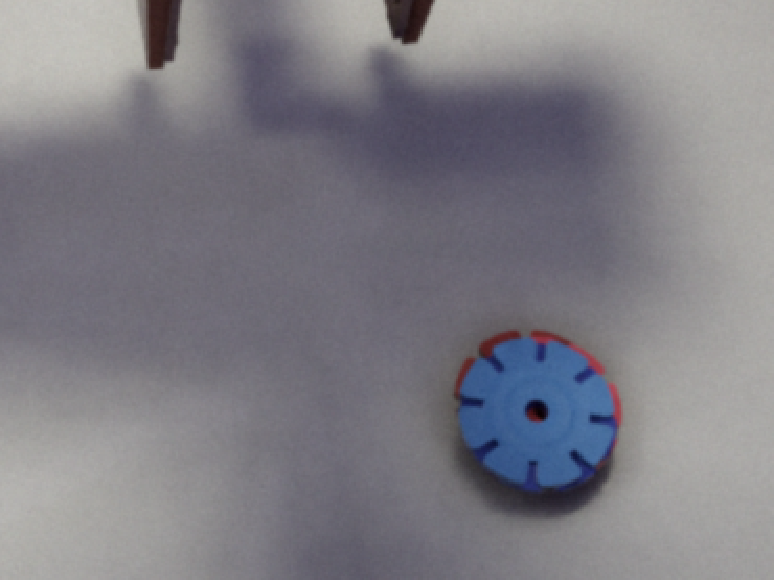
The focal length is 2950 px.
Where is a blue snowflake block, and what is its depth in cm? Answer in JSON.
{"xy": [488, 388], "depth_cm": 62.0}
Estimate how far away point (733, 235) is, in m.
0.65
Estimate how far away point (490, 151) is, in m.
0.66
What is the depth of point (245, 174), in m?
0.65
